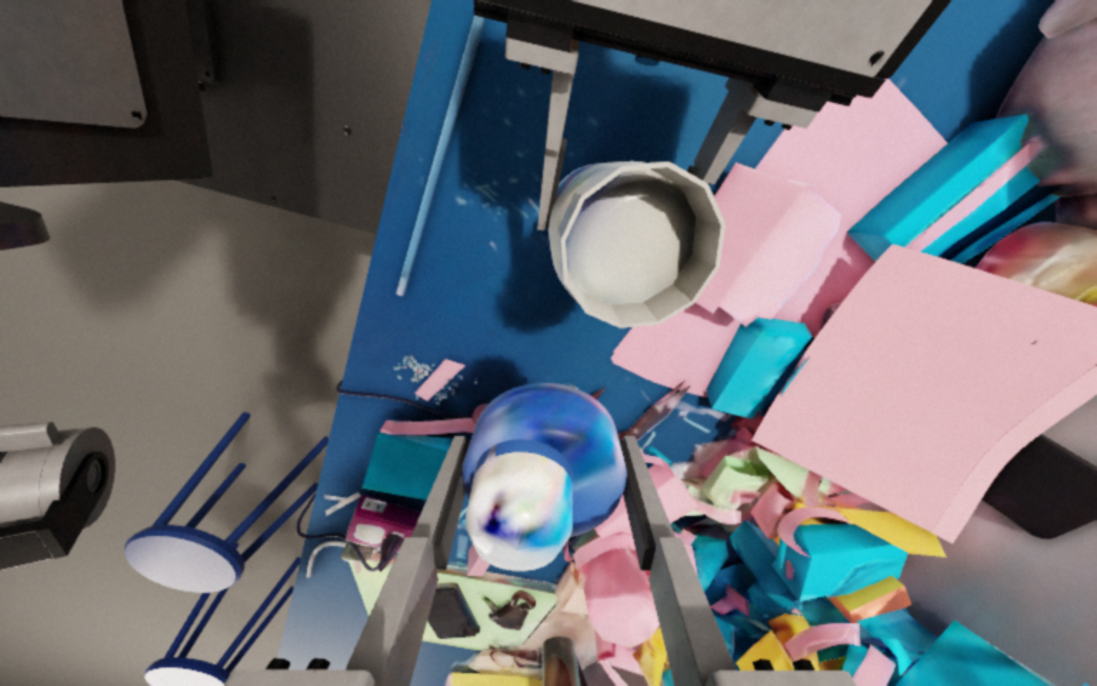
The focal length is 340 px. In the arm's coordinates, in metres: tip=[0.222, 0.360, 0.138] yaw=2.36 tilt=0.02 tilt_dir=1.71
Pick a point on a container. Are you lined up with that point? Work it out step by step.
Container: at (630, 253)
Going straight down, the gripper lands at: (543, 289)
Gap right in the picture ≈ 0.034 m
Gap up in the picture ≈ 0.076 m
Picture right, in the arm's axes = (cos(yaw), sin(yaw)) = (cos(2.36), sin(2.36)) = (-0.710, 0.704)
Picture up, in the arm's axes = (-sin(yaw), cos(yaw)) = (-0.704, -0.710)
Move = gap right × picture right + gap up × picture up = 0.034 × (-0.710, 0.704) + 0.076 × (-0.704, -0.710) = (-0.078, -0.030) m
Goal = tip + move = (0.222, 0.360) + (-0.078, -0.030) = (0.144, 0.330) m
Length of the move = √((-0.078)² + (-0.030)²) = 0.084 m
Lined up (within 0.02 m)? 0.084 ≥ 0.02, so no
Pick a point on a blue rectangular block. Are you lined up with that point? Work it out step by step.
Blue rectangular block: at (982, 196)
Going straight down, the gripper lands at: (543, 289)
Gap right in the picture ≈ 0.331 m
Gap up in the picture ≈ 0.084 m
Picture right, in the arm's axes = (cos(yaw), sin(yaw)) = (cos(2.36), sin(2.36)) = (-0.710, 0.704)
Picture up, in the arm's axes = (-sin(yaw), cos(yaw)) = (-0.704, -0.710)
Move = gap right × picture right + gap up × picture up = 0.331 × (-0.710, 0.704) + 0.084 × (-0.704, -0.710) = (-0.294, 0.173) m
Goal = tip + move = (0.222, 0.360) + (-0.294, 0.173) = (-0.072, 0.533) m
Length of the move = √((-0.294)² + 0.173²) = 0.341 m
Lined up (within 0.02 m)? 0.341 ≥ 0.02, so no
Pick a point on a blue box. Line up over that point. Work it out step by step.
Blue box: at (394, 456)
Going straight down, the gripper lands at: (543, 289)
Gap right in the picture ≈ -0.161 m
Gap up in the picture ≈ -0.173 m
Picture right, in the arm's axes = (cos(yaw), sin(yaw)) = (cos(2.36), sin(2.36)) = (-0.710, 0.704)
Picture up, in the arm's axes = (-sin(yaw), cos(yaw)) = (-0.704, -0.710)
Move = gap right × picture right + gap up × picture up = -0.161 × (-0.710, 0.704) + (-0.173) × (-0.704, -0.710) = (0.236, 0.009) m
Goal = tip + move = (0.222, 0.360) + (0.236, 0.009) = (0.458, 0.369) m
Length of the move = √(0.236² + 0.009²) = 0.236 m
Lined up before the move (within 0.02 m)? 0.236 ≥ 0.02, so no
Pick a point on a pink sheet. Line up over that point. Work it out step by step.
Pink sheet: at (879, 416)
Going straight down, the gripper lands at: (543, 289)
Gap right in the picture ≈ 0.302 m
Gap up in the picture ≈ -0.096 m
Picture right, in the arm's axes = (cos(yaw), sin(yaw)) = (cos(2.36), sin(2.36)) = (-0.710, 0.704)
Picture up, in the arm's axes = (-sin(yaw), cos(yaw)) = (-0.704, -0.710)
Move = gap right × picture right + gap up × picture up = 0.302 × (-0.710, 0.704) + (-0.096) × (-0.704, -0.710) = (-0.147, 0.281) m
Goal = tip + move = (0.222, 0.360) + (-0.147, 0.281) = (0.075, 0.641) m
Length of the move = √((-0.147)² + 0.281²) = 0.317 m
Lined up before the move (within 0.02 m)? 0.317 ≥ 0.02, so no
